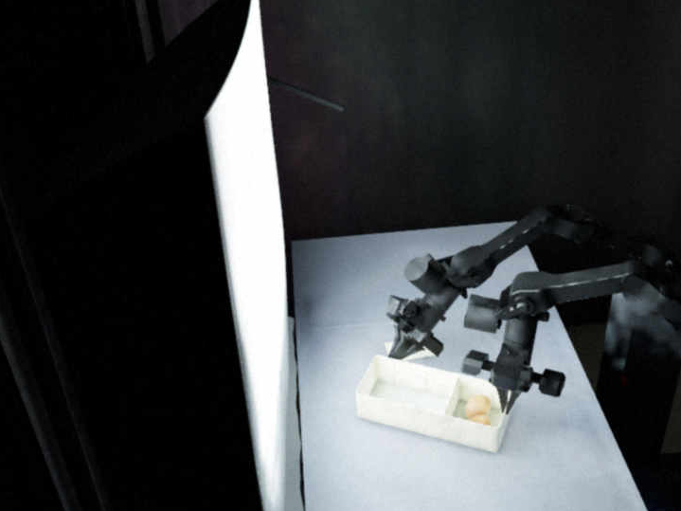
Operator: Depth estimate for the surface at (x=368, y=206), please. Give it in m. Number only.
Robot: 2.66
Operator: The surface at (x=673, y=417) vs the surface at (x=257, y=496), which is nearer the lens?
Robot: surface at (x=257, y=496)
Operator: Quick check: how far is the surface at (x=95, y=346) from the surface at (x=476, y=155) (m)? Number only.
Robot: 1.65
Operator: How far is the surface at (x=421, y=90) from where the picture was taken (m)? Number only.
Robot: 2.48
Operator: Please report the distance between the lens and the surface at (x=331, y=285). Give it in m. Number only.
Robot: 2.03
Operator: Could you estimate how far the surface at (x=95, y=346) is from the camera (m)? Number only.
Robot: 1.24
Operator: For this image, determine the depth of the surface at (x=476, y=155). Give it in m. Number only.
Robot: 2.60
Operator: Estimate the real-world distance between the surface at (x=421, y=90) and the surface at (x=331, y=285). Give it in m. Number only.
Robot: 0.77
